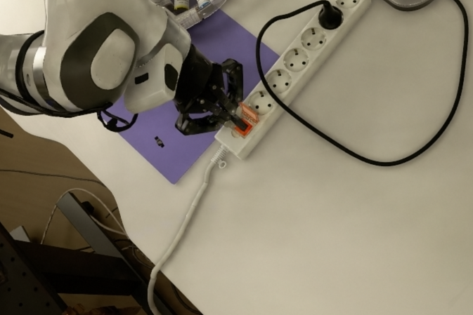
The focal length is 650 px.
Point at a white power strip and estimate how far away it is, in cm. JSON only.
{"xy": [319, 46], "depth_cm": 99.2}
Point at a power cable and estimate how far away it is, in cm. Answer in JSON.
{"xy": [206, 184], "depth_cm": 97.4}
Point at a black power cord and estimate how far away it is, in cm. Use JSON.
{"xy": [264, 80], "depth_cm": 94.0}
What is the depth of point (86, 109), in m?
0.702
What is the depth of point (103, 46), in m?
0.694
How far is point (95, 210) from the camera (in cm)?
178.4
